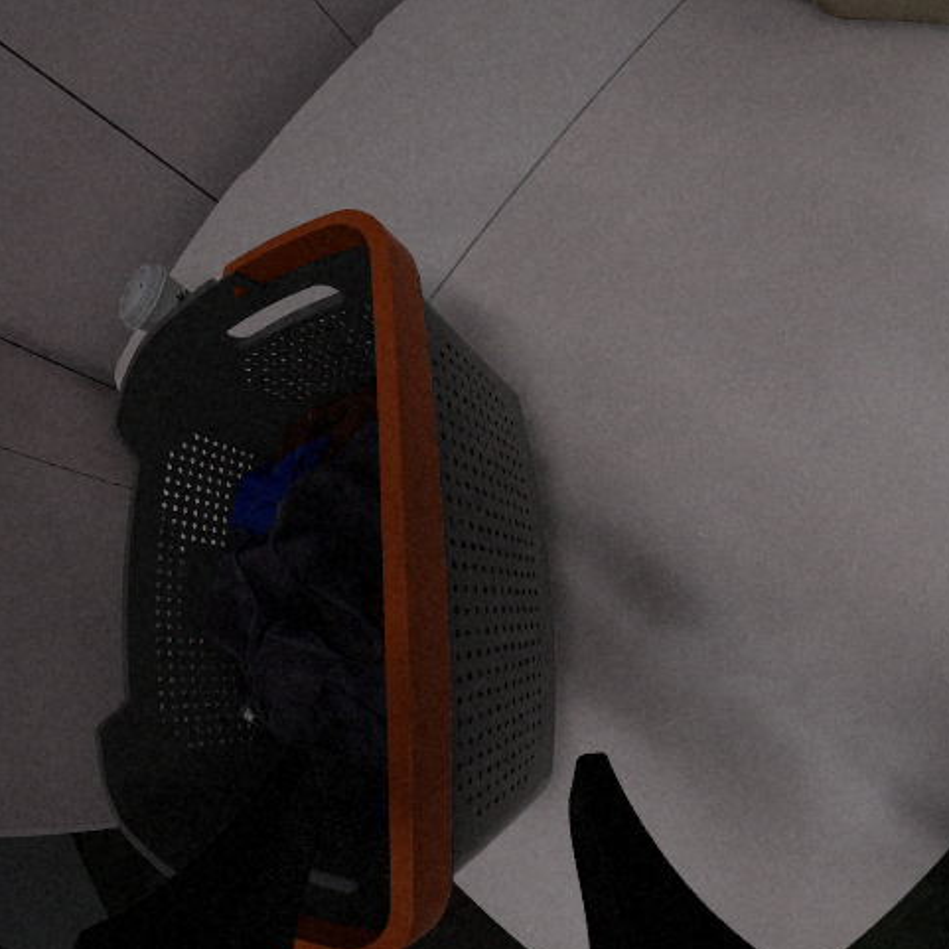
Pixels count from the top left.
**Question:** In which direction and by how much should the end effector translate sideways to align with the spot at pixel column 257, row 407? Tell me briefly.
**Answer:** 7.5 inches left.

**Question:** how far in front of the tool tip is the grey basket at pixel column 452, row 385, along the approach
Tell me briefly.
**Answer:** About 7.8 inches along the axis.

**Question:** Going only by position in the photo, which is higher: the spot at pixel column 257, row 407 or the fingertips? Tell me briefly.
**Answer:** The spot at pixel column 257, row 407 is higher in the photo.

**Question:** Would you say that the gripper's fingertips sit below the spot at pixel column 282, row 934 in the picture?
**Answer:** No.

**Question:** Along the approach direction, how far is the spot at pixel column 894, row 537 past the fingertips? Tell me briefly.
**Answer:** 5.8 inches along the approach axis.

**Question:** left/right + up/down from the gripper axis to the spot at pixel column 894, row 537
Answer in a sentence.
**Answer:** It's 10.2 inches right and 1.5 inches down in the gripper's frame.

